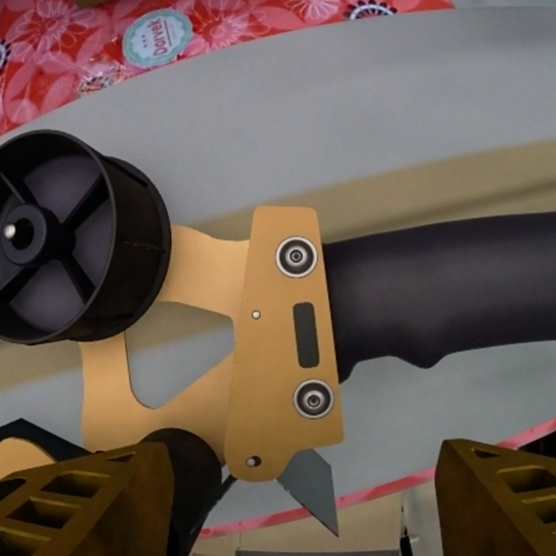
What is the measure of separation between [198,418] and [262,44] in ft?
0.55

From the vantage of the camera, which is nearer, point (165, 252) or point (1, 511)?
point (1, 511)

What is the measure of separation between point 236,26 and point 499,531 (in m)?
0.45

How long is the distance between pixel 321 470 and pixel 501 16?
0.766ft

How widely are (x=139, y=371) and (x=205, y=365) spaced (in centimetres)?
2.9

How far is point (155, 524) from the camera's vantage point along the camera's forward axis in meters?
0.08

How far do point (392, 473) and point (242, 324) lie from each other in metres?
0.11

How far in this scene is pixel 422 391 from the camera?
0.541 ft

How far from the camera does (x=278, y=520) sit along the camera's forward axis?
0.34m

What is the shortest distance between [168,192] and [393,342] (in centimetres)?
11.2

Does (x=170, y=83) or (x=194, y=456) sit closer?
(x=194, y=456)

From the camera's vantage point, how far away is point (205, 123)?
18.0cm

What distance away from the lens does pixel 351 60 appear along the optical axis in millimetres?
180

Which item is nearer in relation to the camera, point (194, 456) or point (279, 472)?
point (279, 472)

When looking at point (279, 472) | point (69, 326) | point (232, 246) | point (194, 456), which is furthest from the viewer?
point (232, 246)

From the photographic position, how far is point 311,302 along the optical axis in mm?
103

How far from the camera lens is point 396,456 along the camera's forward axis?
6.40 inches

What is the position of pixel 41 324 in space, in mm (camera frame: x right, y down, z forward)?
(-90, 17, 149)

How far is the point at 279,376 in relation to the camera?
0.10 m

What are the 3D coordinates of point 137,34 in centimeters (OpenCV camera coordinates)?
(-14.6, -25.5, 38.8)

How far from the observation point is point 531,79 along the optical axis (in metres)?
0.18

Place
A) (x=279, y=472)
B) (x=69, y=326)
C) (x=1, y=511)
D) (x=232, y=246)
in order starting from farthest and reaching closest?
(x=232, y=246), (x=69, y=326), (x=279, y=472), (x=1, y=511)

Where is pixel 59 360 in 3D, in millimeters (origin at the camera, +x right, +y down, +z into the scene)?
(-96, 35, 172)
